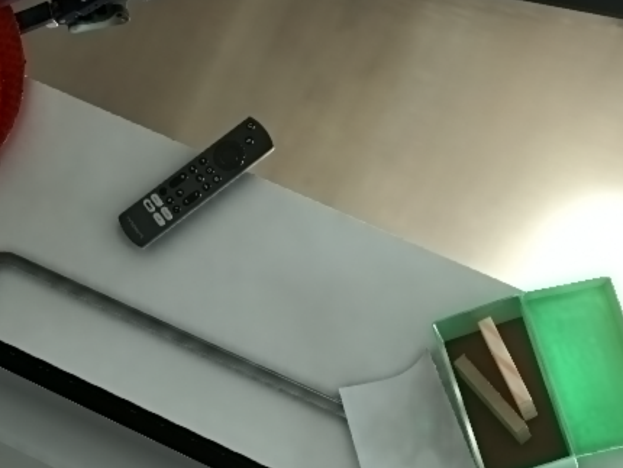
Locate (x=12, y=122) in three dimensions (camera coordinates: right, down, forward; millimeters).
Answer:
(-276, -103, 1902)

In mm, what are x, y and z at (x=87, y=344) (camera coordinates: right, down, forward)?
(-201, 99, 1851)

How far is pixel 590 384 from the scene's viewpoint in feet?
5.66

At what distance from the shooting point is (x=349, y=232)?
183.7cm

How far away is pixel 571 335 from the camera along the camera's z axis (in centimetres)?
173.8

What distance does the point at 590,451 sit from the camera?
1.69 metres

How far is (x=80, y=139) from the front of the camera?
1908mm

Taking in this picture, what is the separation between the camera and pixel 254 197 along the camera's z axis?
73.31 inches

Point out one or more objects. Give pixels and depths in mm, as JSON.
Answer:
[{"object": "black remote control", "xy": [212, 161], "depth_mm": 1860}, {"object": "television", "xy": [19, 391], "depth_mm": 1233}]

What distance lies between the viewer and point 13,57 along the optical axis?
6.355 ft

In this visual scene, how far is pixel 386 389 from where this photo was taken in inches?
70.18
